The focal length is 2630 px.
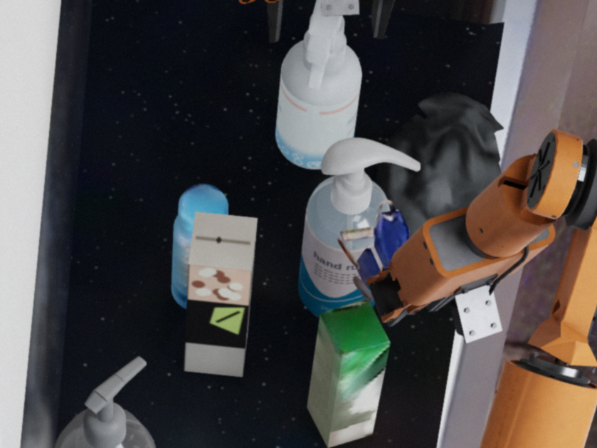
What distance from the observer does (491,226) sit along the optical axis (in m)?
1.608

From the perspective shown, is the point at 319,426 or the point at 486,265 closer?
the point at 486,265

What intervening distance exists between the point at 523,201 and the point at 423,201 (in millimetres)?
583

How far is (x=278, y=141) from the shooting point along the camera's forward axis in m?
2.176

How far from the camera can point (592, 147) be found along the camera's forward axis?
5.070 feet

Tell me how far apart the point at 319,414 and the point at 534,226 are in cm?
49.1

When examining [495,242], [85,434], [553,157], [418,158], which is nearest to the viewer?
[553,157]

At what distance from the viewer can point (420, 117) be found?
2.209 meters

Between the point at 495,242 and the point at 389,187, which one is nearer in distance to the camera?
the point at 495,242

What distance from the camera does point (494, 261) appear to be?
166.8 centimetres

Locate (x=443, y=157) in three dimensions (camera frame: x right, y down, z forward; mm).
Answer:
(119, -54, 2163)

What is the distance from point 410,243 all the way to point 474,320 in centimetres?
8.0

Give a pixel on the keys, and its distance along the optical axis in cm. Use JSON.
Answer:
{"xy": [389, 237], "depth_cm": 186.9}

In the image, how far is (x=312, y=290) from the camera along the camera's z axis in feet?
6.798

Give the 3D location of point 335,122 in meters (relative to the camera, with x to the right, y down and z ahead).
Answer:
(0.030, -0.082, 2.123)

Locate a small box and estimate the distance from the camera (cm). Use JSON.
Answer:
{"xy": [224, 258], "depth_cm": 193.8}

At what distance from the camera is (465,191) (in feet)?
7.087

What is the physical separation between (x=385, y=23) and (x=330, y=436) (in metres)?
0.321

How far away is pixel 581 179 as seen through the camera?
1523mm
